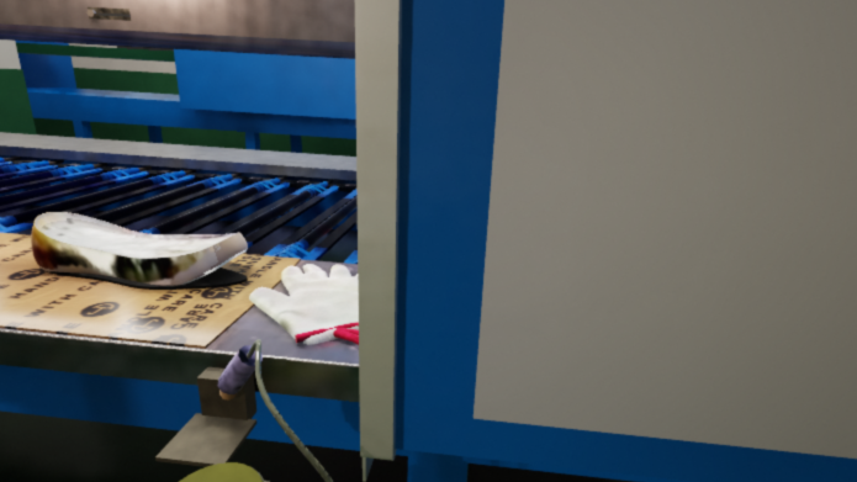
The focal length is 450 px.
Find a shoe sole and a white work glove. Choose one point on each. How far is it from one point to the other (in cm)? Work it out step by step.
Shoe sole: pixel (165, 258), depth: about 53.5 cm
White work glove: pixel (308, 314), depth: about 49.1 cm
Offset across the image: about 19.3 cm
Depth offset = 53.5 - 49.1 = 4.4 cm
Distance = sqrt(offset across the image^2 + depth offset^2) = sqrt(19.3^2 + 4.4^2) = 19.8 cm
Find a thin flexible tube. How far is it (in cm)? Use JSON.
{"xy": [299, 441], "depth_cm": 33.5}
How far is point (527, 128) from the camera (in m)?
0.291
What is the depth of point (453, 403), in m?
0.371
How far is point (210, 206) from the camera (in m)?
0.995
